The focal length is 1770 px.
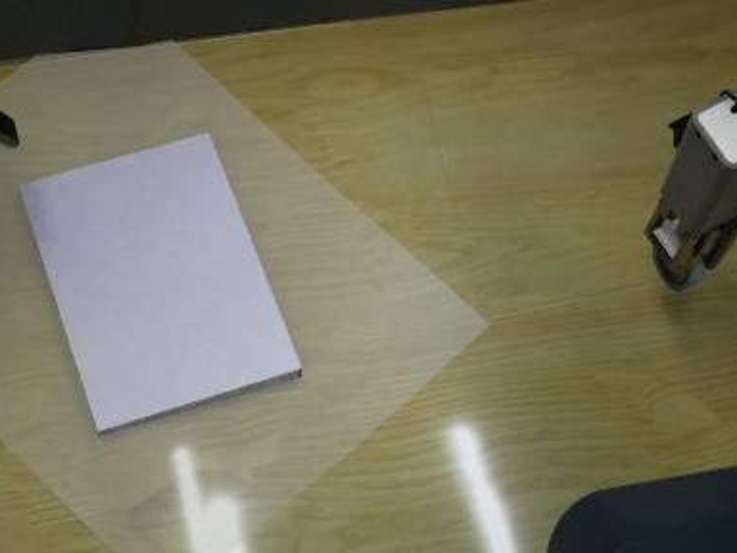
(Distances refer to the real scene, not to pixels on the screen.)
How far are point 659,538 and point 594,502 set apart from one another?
0.112 feet

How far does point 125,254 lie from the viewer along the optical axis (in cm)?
126.5

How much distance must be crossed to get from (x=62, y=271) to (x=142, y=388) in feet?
0.367

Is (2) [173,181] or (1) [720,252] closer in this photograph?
(1) [720,252]

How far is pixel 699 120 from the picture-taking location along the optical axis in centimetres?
102.7

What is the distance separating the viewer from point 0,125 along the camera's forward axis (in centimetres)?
116.3

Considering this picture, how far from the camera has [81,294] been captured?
4.091ft

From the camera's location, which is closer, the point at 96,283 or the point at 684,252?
the point at 684,252

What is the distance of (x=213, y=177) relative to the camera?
4.270 feet

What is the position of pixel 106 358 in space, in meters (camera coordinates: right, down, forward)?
(-0.180, 0.056, 1.221)

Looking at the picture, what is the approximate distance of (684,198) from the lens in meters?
1.082

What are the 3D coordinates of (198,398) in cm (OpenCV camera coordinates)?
(-11.6, 8.3, 120.7)

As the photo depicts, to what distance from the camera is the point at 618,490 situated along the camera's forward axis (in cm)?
47.9

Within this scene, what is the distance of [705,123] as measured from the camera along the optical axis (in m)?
1.026

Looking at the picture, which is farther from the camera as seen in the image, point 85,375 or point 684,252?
point 85,375

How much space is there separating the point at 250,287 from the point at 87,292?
0.114 m

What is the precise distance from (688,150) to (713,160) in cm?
2.7
